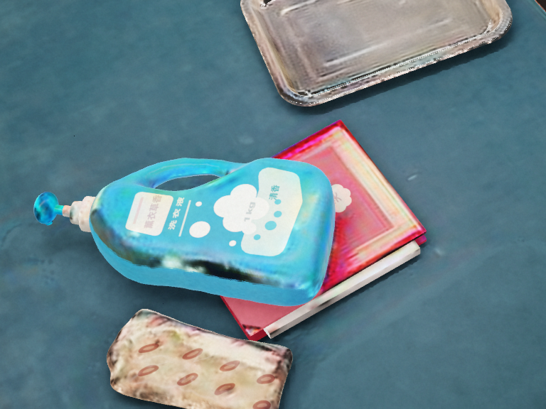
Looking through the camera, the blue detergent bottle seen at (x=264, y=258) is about 1085mm away.
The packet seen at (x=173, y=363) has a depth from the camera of 1107mm.
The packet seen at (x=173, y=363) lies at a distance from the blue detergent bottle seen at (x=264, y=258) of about 129mm.
